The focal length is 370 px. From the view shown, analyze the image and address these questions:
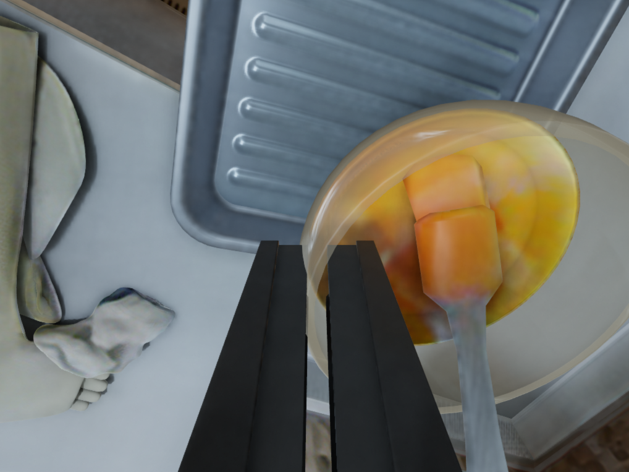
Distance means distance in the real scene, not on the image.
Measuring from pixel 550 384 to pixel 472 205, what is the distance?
0.578 m

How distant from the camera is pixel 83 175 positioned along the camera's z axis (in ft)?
0.962

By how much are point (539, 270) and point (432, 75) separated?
0.221 meters

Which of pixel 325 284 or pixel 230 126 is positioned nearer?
pixel 325 284

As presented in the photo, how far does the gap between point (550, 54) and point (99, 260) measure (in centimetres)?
43.0

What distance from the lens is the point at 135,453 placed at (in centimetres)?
50.8

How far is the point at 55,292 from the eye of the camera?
0.356 m

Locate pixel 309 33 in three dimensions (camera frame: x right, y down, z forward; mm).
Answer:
(-3, -149, 272)

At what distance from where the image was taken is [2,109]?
25.5 cm

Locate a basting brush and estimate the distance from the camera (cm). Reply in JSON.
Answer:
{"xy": [454, 226], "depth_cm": 10.3}

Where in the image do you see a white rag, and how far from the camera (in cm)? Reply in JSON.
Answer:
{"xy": [111, 328], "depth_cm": 35.9}

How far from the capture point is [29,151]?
28.0cm

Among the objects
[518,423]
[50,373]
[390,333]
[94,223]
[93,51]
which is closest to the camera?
[390,333]

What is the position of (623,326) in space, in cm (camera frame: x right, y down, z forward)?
(41.3, 12.1, 49.4)

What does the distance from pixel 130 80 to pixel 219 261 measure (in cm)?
17.4

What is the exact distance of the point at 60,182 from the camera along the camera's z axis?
0.294 m

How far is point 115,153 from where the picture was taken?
0.303 meters

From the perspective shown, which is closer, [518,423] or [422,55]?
[422,55]

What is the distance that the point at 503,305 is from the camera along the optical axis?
0.439 feet
